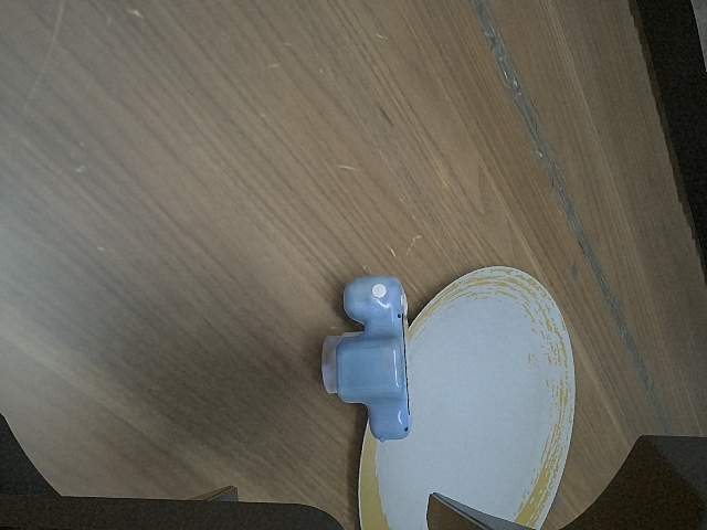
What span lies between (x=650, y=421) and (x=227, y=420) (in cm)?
59.8

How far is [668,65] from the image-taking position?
534 millimetres

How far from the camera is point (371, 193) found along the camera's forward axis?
0.27 metres

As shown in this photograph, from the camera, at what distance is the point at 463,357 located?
0.33 meters

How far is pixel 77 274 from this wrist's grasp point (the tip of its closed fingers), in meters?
0.14

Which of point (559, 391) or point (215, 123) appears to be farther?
point (559, 391)

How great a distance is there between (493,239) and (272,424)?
22.4 centimetres

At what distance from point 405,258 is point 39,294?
0.20 metres

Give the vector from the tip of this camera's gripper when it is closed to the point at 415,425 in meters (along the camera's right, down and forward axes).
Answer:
(0.051, 0.033, 0.157)

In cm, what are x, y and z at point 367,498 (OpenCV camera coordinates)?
(0.9, 14.5, 26.6)

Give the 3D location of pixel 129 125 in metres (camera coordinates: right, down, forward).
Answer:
(-0.099, -0.062, 0.190)

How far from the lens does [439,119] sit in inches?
12.08

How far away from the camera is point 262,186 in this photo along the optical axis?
228 millimetres

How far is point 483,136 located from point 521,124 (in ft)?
0.18

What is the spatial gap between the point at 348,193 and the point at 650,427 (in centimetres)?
57.5

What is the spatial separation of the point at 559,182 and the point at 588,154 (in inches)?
2.55

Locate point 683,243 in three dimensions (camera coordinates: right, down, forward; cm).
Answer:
(47.8, -3.1, 62.2)

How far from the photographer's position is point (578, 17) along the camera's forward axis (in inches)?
16.37

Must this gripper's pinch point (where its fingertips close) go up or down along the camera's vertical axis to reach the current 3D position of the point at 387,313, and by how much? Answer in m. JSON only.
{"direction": "up", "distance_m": 0.056}

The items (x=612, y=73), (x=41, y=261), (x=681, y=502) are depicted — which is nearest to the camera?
(x=681, y=502)

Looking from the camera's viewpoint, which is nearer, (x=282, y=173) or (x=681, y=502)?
(x=681, y=502)

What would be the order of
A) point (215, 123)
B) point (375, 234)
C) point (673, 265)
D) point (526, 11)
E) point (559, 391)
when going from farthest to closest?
point (673, 265) > point (559, 391) > point (526, 11) > point (375, 234) > point (215, 123)

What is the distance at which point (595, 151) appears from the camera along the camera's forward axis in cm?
45.0

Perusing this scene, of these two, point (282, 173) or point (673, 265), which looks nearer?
point (282, 173)

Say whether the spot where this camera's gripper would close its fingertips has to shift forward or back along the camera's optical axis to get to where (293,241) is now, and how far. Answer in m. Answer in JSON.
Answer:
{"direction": "forward", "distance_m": 0.095}

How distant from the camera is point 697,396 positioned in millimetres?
697

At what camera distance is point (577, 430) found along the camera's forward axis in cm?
45.4
